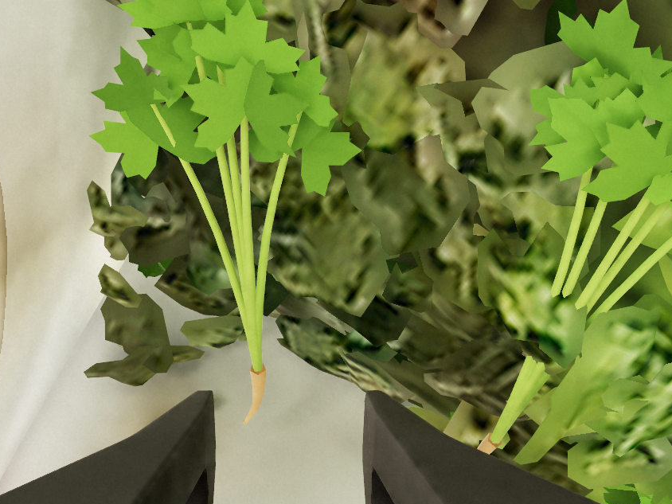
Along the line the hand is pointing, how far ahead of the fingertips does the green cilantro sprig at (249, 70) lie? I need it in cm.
3.4 cm.
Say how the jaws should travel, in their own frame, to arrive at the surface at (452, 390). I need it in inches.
1.7 in right, 1.5 in down, 2.8 in forward.
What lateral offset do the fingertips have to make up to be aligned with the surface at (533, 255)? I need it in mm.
52 mm right.
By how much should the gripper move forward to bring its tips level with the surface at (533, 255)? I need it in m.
0.043 m.
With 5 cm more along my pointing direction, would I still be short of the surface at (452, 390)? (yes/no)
Yes.
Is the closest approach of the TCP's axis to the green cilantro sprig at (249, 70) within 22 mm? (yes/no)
No.
